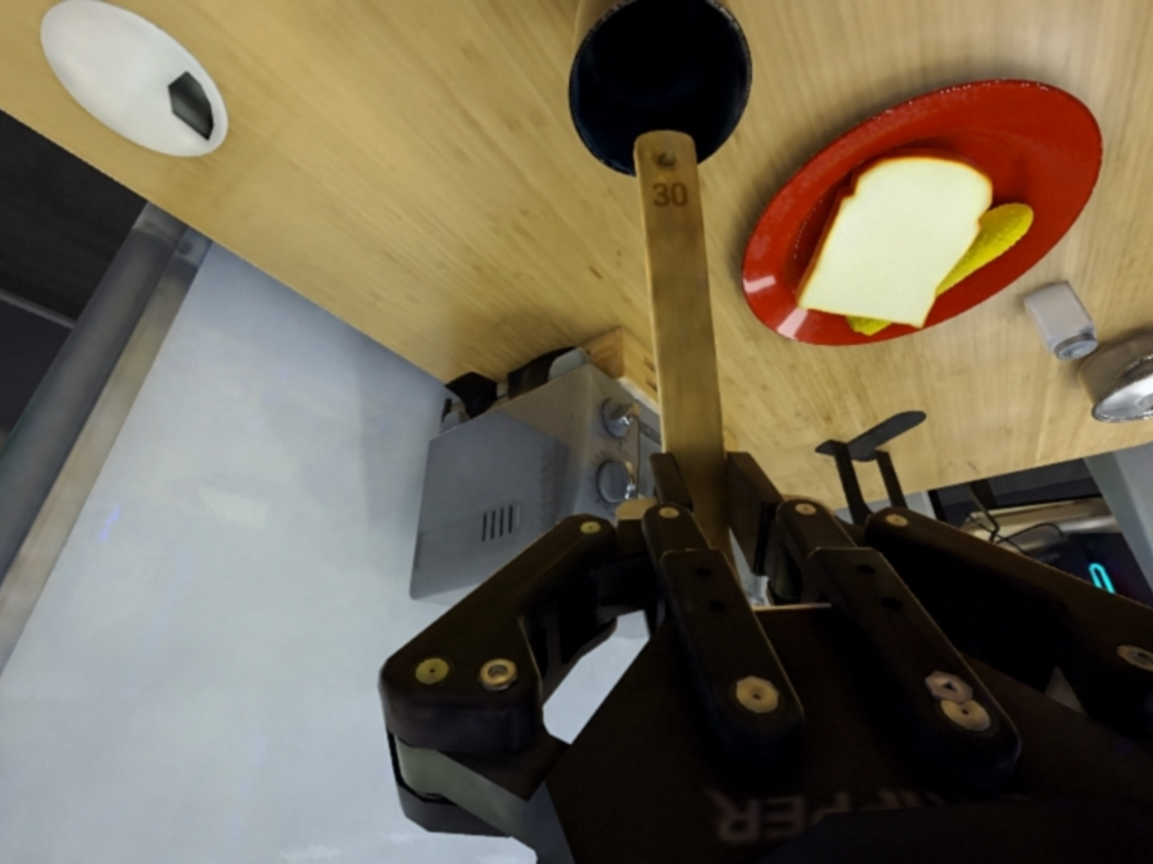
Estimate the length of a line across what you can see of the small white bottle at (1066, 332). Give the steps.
Actual size ~ 7.3 cm
Endpoints: (1044, 288), (1079, 356)
Size in pixels = sqrt((1079 - 1044)**2 + (356 - 288)**2) = 76 px
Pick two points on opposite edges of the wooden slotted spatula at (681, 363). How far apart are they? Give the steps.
Actual size ~ 2.1 cm
Endpoints: (654, 367), (717, 360)
Size in pixels = sqrt((717 - 654)**2 + (367 - 360)**2) = 63 px
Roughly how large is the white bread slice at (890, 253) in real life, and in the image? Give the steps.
Actual size ~ 13.4 cm
Endpoints: (864, 317), (935, 148)
Size in pixels = sqrt((935 - 864)**2 + (317 - 148)**2) = 183 px
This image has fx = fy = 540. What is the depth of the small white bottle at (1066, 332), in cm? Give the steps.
Depth = focal length * actual size / size in pixels = 540 * 7.3 / 76 = 51.9 cm
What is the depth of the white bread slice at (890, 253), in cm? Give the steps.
Depth = focal length * actual size / size in pixels = 540 * 13.4 / 183 = 39.5 cm
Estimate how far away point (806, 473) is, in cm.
88.5
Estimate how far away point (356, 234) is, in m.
0.446
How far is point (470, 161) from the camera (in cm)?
39.3
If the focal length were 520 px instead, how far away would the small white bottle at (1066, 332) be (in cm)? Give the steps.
Depth = focal length * actual size / size in pixels = 520 * 7.3 / 76 = 49.9 cm
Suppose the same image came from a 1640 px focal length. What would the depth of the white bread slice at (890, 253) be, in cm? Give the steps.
Depth = focal length * actual size / size in pixels = 1640 * 13.4 / 183 = 120.1 cm
